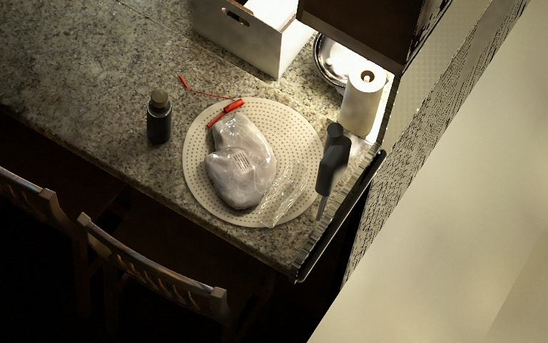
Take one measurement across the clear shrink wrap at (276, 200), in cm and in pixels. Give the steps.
Physical size ≈ 20.4 cm
Edge pixels: (259, 221), (305, 166)
Size in pixels = √((305 - 259)² + (221 - 166)²) = 72 px
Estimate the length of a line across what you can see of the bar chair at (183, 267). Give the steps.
Physical size ≈ 58.5 cm
Edge pixels: (102, 262), (279, 273)
Size in pixels = √((279 - 102)² + (273 - 262)²) = 177 px
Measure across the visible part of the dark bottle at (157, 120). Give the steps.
Physical size ≈ 7.1 cm
Edge pixels: (146, 120), (171, 120)
Size in pixels = 171 - 146 = 25 px
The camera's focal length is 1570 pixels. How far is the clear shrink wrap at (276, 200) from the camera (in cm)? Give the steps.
Distance = focal length × physical size / size in pixels = 1570 × 20.4 / 72 = 444.8 cm
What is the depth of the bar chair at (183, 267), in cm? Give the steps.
Distance = focal length × physical size / size in pixels = 1570 × 58.5 / 177 = 518.9 cm
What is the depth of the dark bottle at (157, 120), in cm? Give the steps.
Distance = focal length × physical size / size in pixels = 1570 × 7.1 / 25 = 445.9 cm
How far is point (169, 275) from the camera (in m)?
4.294
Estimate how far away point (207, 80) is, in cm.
469.4
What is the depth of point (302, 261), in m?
4.341
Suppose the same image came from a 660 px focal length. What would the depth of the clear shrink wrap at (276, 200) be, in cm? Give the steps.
Distance = focal length × physical size / size in pixels = 660 × 20.4 / 72 = 187.0 cm
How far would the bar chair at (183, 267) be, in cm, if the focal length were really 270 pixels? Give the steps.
Distance = focal length × physical size / size in pixels = 270 × 58.5 / 177 = 89.2 cm
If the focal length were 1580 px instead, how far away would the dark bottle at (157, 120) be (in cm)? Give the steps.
Distance = focal length × physical size / size in pixels = 1580 × 7.1 / 25 = 448.7 cm
